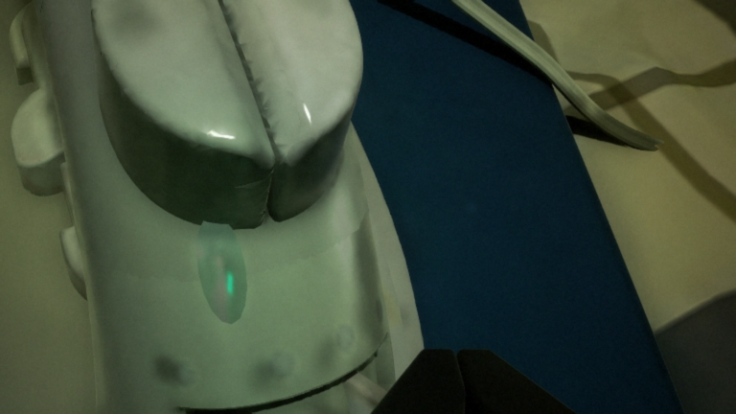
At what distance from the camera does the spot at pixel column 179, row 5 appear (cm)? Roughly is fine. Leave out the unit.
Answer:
8
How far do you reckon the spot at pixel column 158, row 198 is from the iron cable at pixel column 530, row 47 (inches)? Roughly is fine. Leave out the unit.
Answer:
8
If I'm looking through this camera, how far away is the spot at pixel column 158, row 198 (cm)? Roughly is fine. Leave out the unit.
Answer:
9
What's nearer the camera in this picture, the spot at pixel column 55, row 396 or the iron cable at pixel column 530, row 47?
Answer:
spot at pixel column 55, row 396
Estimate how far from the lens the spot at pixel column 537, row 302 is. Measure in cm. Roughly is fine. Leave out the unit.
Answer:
22
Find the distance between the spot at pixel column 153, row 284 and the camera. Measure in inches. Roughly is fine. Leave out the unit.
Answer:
4
